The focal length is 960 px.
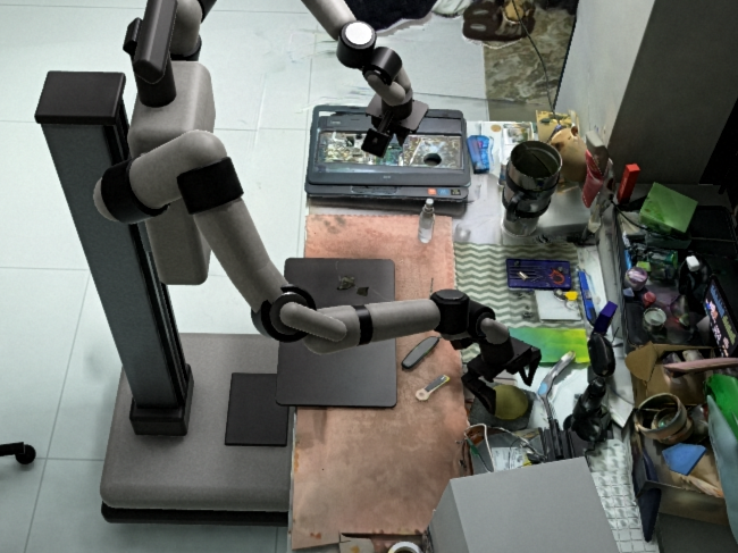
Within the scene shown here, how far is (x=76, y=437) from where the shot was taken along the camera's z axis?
8.163ft

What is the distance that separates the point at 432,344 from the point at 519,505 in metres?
0.518

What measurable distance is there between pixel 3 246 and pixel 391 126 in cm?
159.4

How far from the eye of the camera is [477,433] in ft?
5.591

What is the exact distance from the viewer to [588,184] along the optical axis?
1.886 metres

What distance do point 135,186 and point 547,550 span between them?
783 mm

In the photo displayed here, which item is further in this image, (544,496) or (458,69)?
(458,69)

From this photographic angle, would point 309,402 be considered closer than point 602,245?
Yes

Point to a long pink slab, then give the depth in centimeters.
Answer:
(722, 363), 160.8 centimeters

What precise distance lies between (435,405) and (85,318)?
135.2 centimetres

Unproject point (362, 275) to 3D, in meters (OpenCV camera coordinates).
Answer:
(-0.012, -0.002, 1.890)

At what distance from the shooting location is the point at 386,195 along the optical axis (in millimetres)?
1987

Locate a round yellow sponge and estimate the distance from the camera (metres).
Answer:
(509, 403), 1.723 metres

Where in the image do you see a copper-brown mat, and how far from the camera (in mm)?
[419,454], 1672 mm

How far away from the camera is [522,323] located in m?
1.844

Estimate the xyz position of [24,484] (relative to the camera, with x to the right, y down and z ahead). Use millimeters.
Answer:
(-871, 525, 2407)

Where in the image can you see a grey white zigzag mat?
(483, 278)

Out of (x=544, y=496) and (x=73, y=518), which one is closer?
(x=544, y=496)

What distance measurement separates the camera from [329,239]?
1.951 metres

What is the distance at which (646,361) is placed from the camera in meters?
1.614

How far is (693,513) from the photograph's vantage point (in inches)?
60.99

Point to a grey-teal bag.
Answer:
(719, 440)
